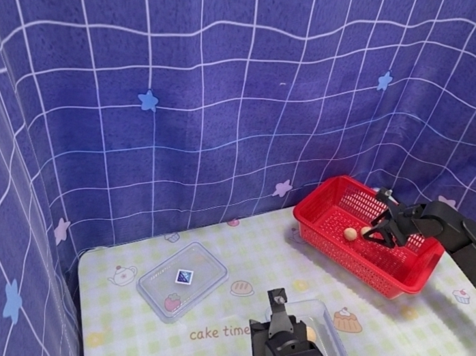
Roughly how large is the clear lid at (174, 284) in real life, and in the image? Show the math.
Physical size: about 20.8 cm
Edge pixels: (150, 304), (213, 253)
Apparent size = sqrt((213 - 150)^2 + (304 - 253)^2) = 81 px
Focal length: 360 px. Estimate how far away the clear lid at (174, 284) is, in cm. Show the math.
Depth = focal length * physical size / apparent size = 360 * 20.8 / 81 = 92.4 cm
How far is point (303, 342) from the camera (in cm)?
59.4
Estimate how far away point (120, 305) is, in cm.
85.9
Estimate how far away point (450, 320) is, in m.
0.88
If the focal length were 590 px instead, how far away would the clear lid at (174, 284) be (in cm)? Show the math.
Depth = focal length * physical size / apparent size = 590 * 20.8 / 81 = 151.5 cm
